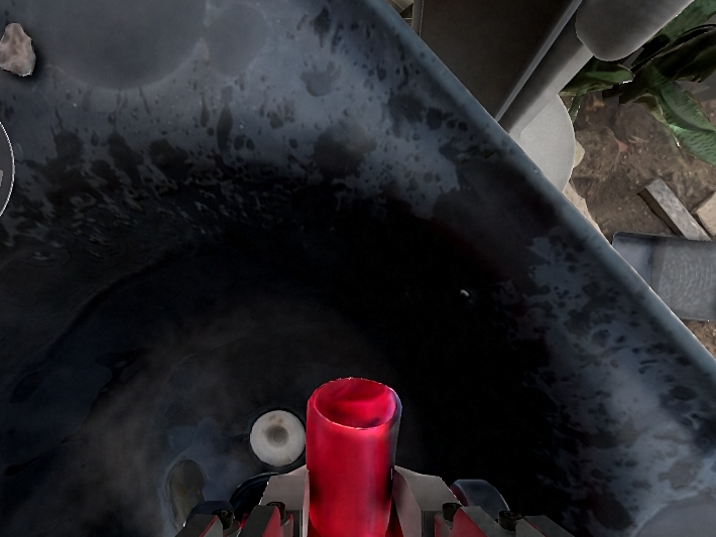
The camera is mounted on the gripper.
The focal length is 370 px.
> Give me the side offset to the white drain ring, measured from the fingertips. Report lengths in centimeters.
left 7cm
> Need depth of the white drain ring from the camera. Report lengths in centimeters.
41cm
